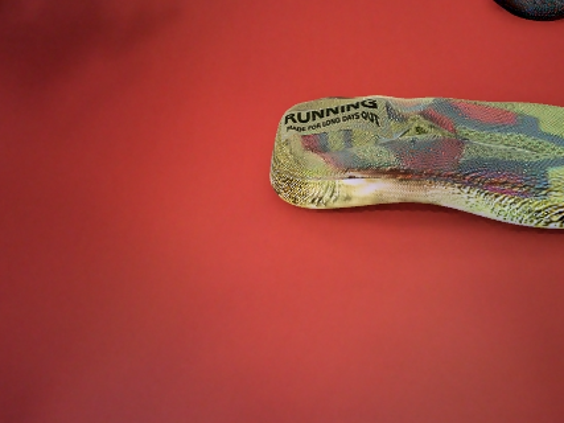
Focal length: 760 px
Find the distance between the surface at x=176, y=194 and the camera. 53.3 centimeters
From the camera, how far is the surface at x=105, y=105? 60.7 centimeters
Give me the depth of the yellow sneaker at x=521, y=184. 44.5 centimeters
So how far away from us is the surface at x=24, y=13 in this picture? 70.9 centimeters
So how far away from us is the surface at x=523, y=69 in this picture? 55.4 centimeters
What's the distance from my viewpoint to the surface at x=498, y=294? 44.2 centimeters
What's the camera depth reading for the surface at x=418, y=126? 47.7 centimeters
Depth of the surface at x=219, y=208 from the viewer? 51.8 centimeters
